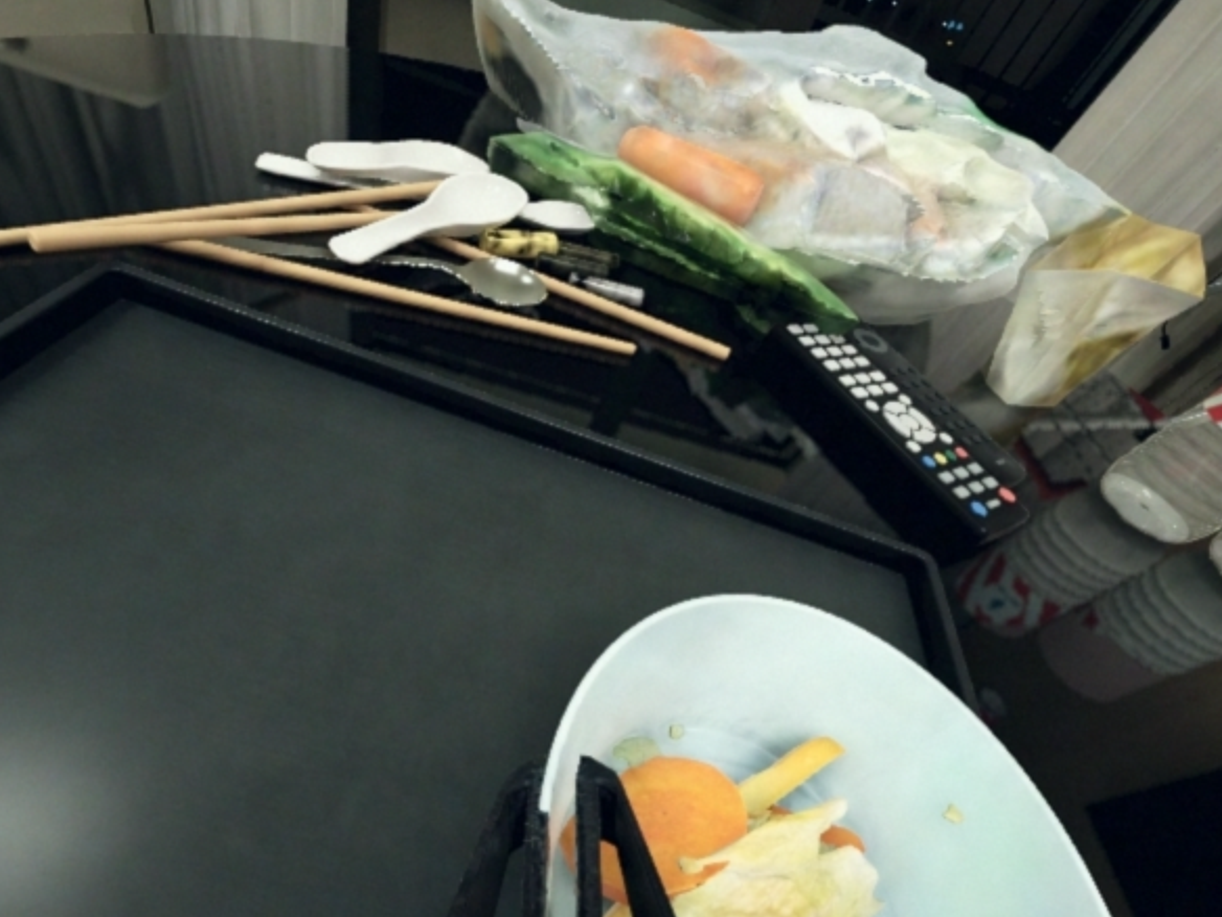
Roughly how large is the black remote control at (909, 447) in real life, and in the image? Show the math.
True size ≈ 16.2 cm
Edge pixels: (784, 322), (999, 537)
Apparent size = √((999 − 784)² + (537 − 322)²) = 304 px
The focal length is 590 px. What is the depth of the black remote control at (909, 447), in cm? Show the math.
Depth = focal length × true size / apparent size = 590 × 16.2 / 304 = 31.4 cm
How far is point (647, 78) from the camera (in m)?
0.409
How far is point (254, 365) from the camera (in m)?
0.227
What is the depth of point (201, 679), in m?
0.153
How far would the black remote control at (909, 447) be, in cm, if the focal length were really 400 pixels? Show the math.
Depth = focal length × true size / apparent size = 400 × 16.2 / 304 = 21.3 cm
